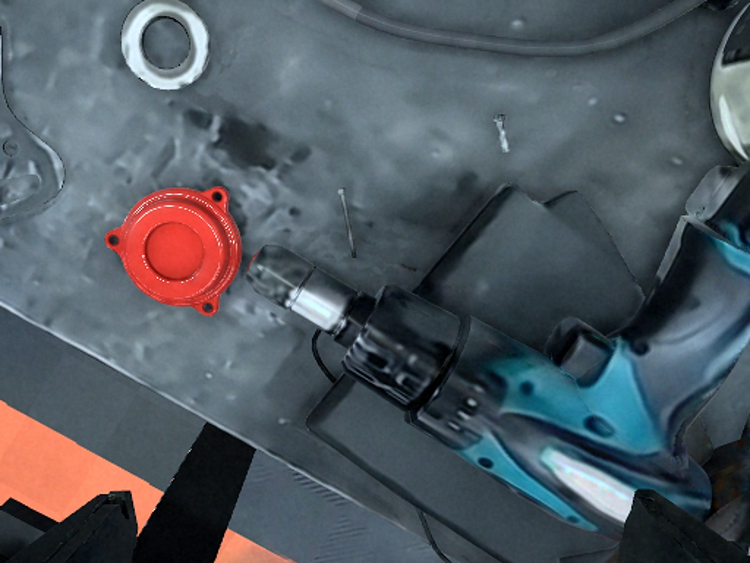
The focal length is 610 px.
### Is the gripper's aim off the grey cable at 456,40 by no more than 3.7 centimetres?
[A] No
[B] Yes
[A] No

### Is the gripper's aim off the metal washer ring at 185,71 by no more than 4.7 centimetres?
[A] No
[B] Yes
[A] No

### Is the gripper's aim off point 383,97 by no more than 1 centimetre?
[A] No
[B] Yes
[A] No

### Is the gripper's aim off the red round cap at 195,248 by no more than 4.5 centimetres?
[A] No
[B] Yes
[A] No

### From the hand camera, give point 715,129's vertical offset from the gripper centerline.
0.5 centimetres up

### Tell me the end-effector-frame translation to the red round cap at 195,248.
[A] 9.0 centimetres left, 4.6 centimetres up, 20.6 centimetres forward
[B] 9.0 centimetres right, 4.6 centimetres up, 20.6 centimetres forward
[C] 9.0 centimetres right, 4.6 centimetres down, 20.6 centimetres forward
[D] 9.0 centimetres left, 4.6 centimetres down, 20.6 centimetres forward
[D] 9.0 centimetres left, 4.6 centimetres down, 20.6 centimetres forward

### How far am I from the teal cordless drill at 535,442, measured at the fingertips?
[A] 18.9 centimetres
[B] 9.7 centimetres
[A] 18.9 centimetres

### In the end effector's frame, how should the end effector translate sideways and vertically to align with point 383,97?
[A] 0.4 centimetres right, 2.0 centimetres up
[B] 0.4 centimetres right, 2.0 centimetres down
[A] 0.4 centimetres right, 2.0 centimetres up

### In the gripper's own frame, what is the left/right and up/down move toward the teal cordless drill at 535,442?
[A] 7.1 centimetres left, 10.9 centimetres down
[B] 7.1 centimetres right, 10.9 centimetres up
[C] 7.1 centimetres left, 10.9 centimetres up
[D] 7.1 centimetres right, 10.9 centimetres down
[D] 7.1 centimetres right, 10.9 centimetres down

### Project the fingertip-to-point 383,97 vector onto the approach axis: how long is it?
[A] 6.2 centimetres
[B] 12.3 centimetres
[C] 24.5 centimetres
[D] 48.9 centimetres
[C] 24.5 centimetres

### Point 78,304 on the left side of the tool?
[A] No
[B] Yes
[B] Yes

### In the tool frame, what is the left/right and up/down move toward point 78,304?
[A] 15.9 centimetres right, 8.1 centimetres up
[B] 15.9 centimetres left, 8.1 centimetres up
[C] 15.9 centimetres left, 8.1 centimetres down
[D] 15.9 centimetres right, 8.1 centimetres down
[C] 15.9 centimetres left, 8.1 centimetres down

